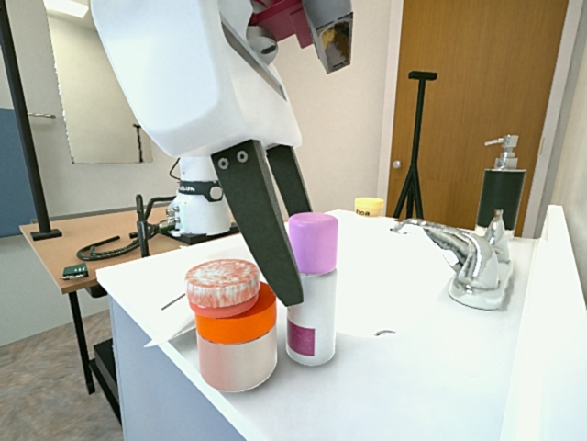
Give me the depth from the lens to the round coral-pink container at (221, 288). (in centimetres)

16.5 centimetres.

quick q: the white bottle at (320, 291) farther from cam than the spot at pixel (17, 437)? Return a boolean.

False

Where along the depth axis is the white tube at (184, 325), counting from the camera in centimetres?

22.9 centimetres.

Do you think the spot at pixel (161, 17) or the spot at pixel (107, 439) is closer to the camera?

The spot at pixel (161, 17).

